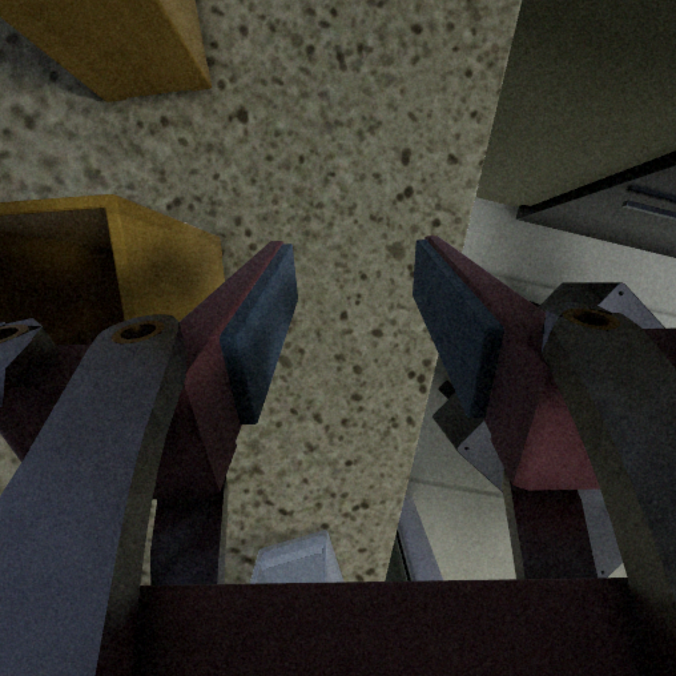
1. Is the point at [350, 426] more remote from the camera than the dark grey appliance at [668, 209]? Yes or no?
no
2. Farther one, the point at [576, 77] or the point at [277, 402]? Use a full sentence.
Of the point at [576, 77] and the point at [277, 402], the one farther from the camera is the point at [576, 77].
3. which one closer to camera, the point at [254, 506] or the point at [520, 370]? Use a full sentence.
Comparing the point at [254, 506] and the point at [520, 370], the smaller distance from the camera belongs to the point at [520, 370].
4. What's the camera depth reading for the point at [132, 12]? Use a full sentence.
The point at [132, 12] appears at a camera distance of 7 inches.
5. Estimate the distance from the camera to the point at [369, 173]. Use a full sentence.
Looking through the camera, the point at [369, 173] is about 11 inches away.
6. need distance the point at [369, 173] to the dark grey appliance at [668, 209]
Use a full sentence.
distance from the point at [369, 173] to the dark grey appliance at [668, 209] is roughly 36 inches
